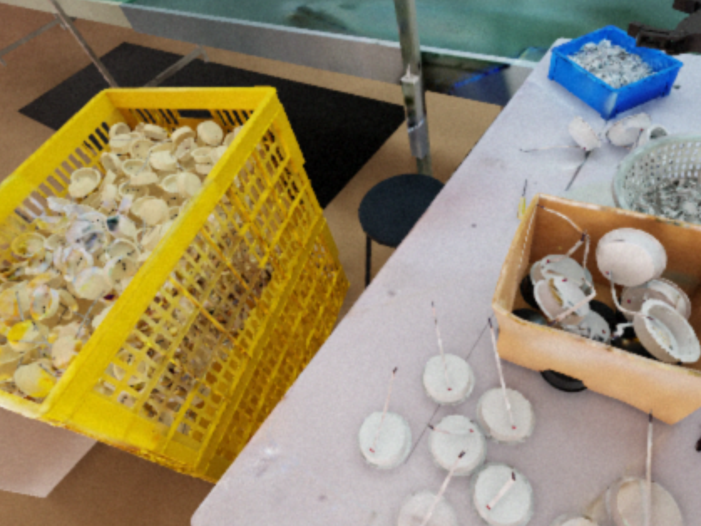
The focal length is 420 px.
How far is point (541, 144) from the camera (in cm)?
82.0
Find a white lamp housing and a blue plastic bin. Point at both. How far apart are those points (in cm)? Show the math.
White lamp housing: pixel (589, 136), depth: about 74.3 cm
Blue plastic bin: pixel (634, 94), depth: about 80.2 cm
Difference across the image: about 15.3 cm
Depth difference = 80.2 - 74.3 = 5.9 cm
Straight-line distance = sqrt(difference across the image^2 + depth difference^2) = sqrt(15.3^2 + 5.9^2) = 16.4 cm
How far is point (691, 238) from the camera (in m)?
0.494
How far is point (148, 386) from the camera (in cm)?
80.6
